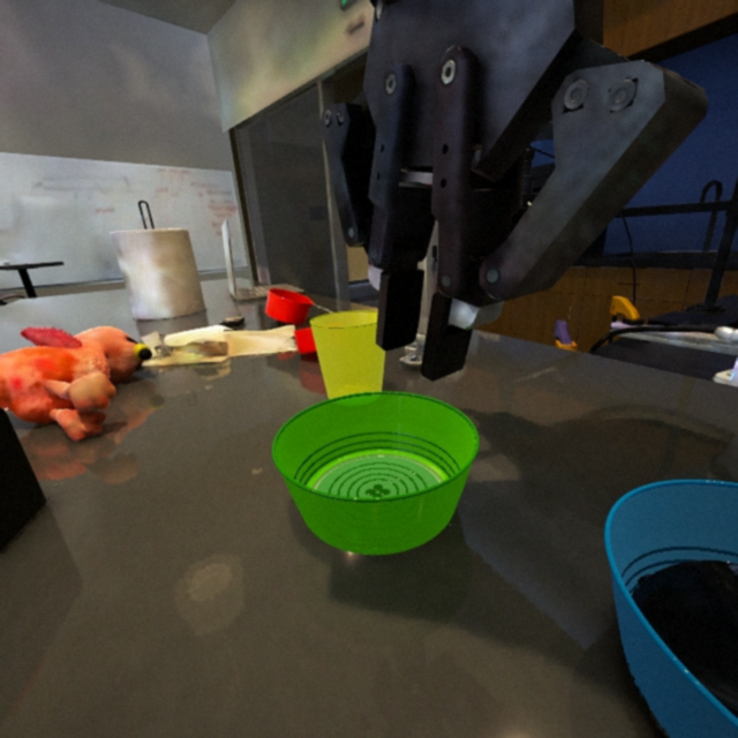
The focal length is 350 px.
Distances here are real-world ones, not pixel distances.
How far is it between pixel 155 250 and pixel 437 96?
93.6 centimetres

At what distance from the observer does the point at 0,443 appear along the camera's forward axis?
8.19 inches

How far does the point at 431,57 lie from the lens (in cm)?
10.8

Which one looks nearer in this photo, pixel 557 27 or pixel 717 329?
pixel 557 27

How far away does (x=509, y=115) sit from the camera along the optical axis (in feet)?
0.315

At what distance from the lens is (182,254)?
2.928 feet

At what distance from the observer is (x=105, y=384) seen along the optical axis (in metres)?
0.320

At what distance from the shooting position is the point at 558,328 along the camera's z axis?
63.4 centimetres

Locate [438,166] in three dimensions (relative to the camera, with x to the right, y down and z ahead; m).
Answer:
(0.021, -0.062, 0.108)

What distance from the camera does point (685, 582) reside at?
0.138m

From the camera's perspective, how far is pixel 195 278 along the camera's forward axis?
93.8 centimetres

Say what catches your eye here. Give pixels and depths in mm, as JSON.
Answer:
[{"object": "paper towel roll", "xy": [149, 262], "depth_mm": 846}, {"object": "pink flamingo plush", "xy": [52, 367], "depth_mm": 347}, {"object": "green bowl", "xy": [376, 494], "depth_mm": 223}]

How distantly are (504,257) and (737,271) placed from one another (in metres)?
2.018

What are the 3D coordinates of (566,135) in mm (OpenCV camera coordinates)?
(46, -55, 83)

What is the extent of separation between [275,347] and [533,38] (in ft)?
1.699

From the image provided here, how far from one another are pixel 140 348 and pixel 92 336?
1.99 inches

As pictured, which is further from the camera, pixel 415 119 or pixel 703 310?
pixel 703 310
